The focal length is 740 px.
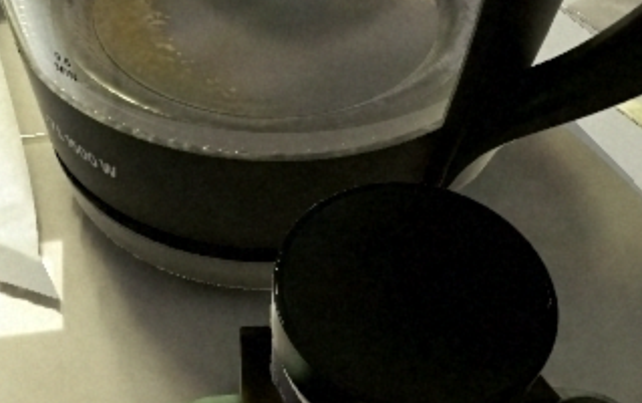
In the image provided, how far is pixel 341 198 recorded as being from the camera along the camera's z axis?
0.131 metres

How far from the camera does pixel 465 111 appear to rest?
0.606ft

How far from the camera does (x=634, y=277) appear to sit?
248mm

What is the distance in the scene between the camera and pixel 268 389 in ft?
0.437

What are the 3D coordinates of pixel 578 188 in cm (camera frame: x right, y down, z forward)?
(8.8, -0.4, 27.3)

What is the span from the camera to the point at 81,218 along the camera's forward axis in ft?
0.790

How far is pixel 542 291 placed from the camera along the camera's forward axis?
0.122 m

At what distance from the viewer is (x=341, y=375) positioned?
0.109m

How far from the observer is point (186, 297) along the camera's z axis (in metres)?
0.224

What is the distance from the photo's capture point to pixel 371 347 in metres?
0.112
